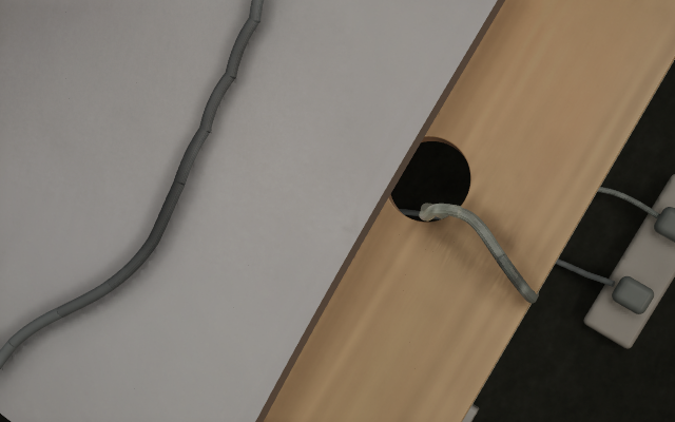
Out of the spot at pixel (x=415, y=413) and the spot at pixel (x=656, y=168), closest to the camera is the spot at pixel (x=415, y=413).
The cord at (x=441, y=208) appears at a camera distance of 52.9 cm.
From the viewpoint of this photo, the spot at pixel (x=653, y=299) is 109.9 cm away.
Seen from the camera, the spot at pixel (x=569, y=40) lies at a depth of 55.2 cm.
